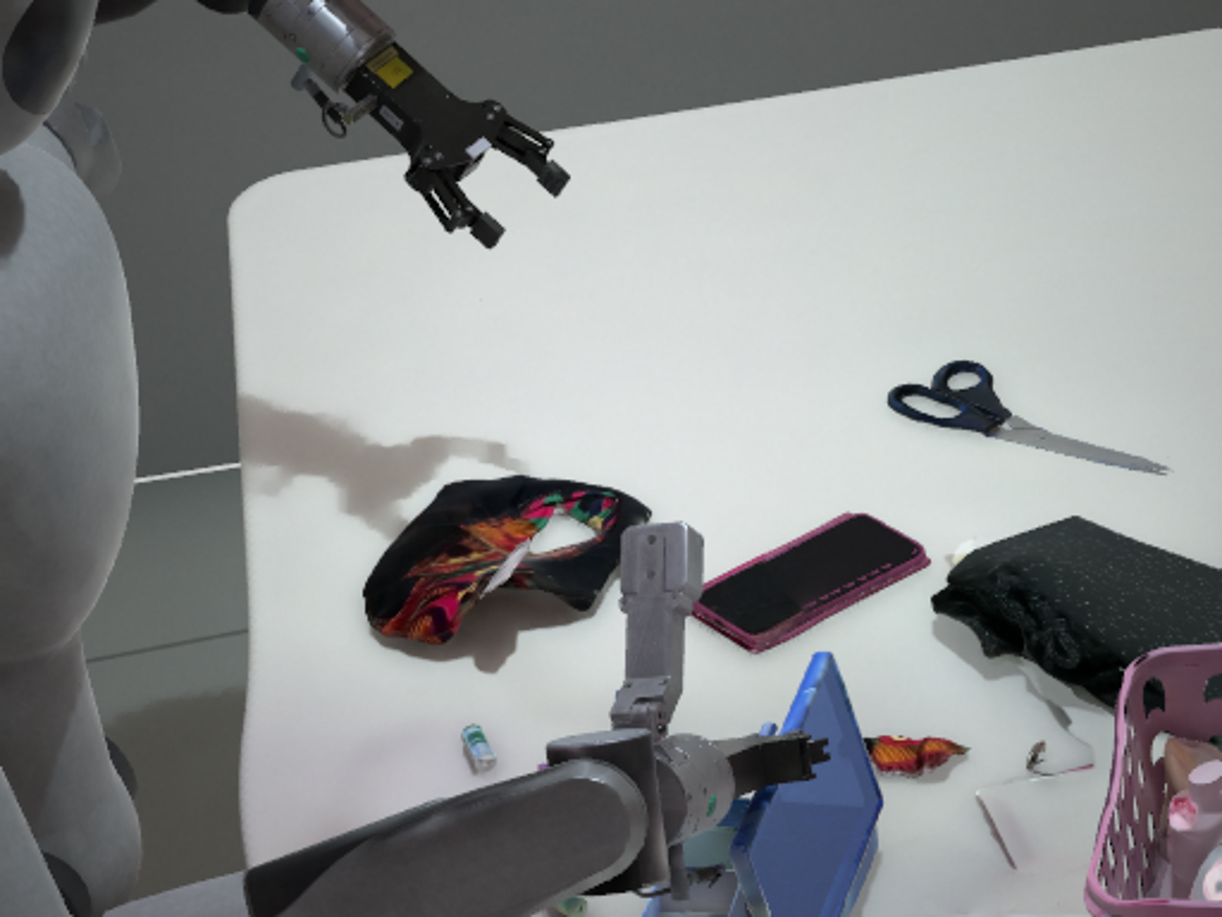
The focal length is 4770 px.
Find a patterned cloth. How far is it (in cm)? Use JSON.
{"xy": [452, 533], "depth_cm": 327.2}
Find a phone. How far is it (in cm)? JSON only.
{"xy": [865, 567], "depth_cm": 318.7}
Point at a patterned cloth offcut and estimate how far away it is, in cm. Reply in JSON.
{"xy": [889, 755], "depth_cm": 301.9}
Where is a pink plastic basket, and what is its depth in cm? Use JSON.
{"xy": [1175, 672], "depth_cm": 287.1}
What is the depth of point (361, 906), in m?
2.53
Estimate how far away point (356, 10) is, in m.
3.15
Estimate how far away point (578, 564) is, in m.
3.21
